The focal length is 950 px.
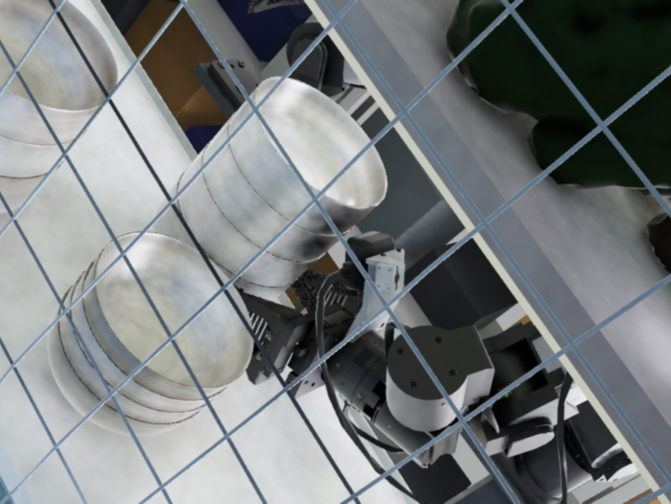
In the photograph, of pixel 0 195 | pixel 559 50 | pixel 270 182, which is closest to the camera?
pixel 559 50

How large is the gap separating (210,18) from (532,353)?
1.917m

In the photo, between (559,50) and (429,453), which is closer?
(559,50)

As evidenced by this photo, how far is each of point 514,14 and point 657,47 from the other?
7.2cm

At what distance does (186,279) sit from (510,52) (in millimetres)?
346

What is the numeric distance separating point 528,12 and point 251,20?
2165 mm

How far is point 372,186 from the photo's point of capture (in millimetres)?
783

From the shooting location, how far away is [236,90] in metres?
1.038

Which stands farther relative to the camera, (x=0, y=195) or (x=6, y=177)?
(x=6, y=177)

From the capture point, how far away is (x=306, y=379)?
0.735 metres

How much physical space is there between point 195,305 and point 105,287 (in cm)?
7.1

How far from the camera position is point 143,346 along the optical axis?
65.1 centimetres

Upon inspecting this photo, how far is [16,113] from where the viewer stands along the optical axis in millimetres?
611

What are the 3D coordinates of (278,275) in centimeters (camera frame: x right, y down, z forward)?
(-4.6, 1.9, 76.2)

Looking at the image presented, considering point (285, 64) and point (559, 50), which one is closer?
point (559, 50)

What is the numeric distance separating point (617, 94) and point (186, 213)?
42.0 cm

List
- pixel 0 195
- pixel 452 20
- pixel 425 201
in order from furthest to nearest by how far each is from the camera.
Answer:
pixel 425 201, pixel 0 195, pixel 452 20

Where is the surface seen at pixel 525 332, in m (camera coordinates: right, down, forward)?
(0.145, 0.061, 0.725)

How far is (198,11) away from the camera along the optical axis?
244.5cm

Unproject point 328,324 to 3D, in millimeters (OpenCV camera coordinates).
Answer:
(-5, 56, 728)

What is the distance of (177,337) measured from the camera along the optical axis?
26.59 inches

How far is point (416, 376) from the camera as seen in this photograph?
0.649 meters

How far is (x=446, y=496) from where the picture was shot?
242.5 cm
